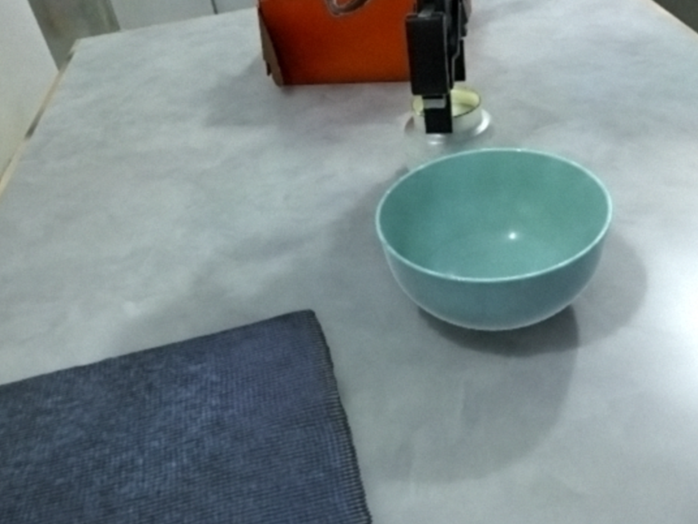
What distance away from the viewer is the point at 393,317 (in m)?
0.53

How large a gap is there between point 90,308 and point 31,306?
51mm

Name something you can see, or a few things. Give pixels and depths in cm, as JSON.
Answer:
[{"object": "mint green bowl", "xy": [496, 205], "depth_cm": 55.7}]

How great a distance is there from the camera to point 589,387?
448 millimetres

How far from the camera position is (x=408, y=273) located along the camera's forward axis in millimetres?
459

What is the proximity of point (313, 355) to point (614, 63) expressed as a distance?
1.620ft

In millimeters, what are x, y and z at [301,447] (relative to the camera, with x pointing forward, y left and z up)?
(446, 27, -108)

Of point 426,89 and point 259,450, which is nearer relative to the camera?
point 259,450

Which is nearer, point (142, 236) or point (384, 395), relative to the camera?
point (384, 395)

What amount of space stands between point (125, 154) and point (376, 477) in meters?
0.50

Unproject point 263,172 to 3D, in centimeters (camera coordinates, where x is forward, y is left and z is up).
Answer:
(71.5, 8.0, 8.4)

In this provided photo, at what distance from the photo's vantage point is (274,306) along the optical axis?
55.6 cm

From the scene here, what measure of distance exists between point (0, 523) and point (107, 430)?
75 mm

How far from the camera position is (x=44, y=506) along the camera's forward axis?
1.450ft

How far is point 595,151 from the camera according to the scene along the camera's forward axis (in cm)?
65.4

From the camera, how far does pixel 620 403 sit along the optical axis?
0.43m

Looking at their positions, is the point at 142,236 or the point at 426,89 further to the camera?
the point at 142,236

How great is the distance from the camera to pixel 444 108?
591 mm
